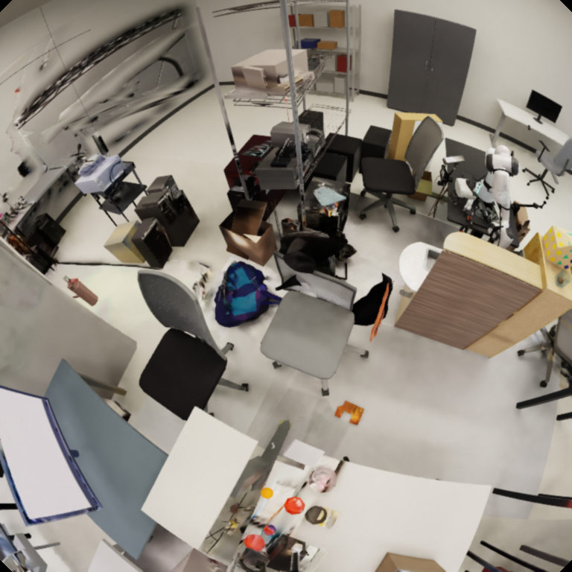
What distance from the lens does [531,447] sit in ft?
4.194

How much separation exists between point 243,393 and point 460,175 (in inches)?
94.42

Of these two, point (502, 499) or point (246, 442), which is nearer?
point (246, 442)

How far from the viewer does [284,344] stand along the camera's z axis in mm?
1515

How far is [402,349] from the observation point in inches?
73.78

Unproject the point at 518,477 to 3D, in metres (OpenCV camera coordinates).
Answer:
(1.822, 1.496, 1.191)

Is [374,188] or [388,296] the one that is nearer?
[388,296]

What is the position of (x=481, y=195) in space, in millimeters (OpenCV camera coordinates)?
(1410, -653, 1543)

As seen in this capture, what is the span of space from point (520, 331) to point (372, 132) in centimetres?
243.2

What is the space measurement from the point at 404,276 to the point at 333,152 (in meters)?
1.671

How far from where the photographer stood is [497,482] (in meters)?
1.228

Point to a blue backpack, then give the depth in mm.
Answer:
(237,296), 2110 mm

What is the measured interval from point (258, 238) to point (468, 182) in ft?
5.410

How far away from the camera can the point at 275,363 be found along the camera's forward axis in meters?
1.862

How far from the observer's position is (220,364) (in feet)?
4.864

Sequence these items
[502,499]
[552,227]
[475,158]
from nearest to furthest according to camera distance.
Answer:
[552,227]
[502,499]
[475,158]

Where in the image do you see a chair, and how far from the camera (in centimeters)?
(307, 321), 156.9 centimeters

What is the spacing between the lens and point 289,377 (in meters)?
1.871

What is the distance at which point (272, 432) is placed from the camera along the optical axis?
168.5cm
